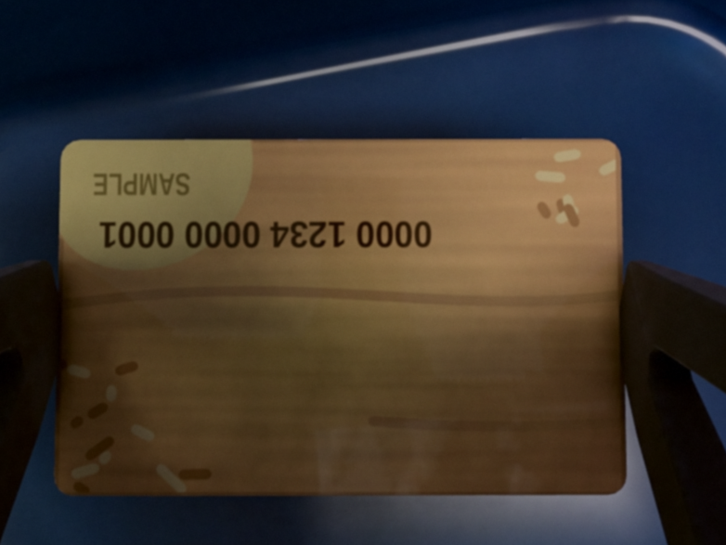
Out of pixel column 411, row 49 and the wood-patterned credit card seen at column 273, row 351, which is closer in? The closer one is the wood-patterned credit card seen at column 273, row 351.
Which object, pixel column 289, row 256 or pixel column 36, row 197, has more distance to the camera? pixel column 36, row 197
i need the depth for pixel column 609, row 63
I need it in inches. Pixel column 609, row 63 sits about 7.9 inches away.
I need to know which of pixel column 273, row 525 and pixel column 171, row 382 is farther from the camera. Pixel column 273, row 525 sits farther back.
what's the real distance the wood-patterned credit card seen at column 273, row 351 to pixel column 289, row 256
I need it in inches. approx 0.6 inches
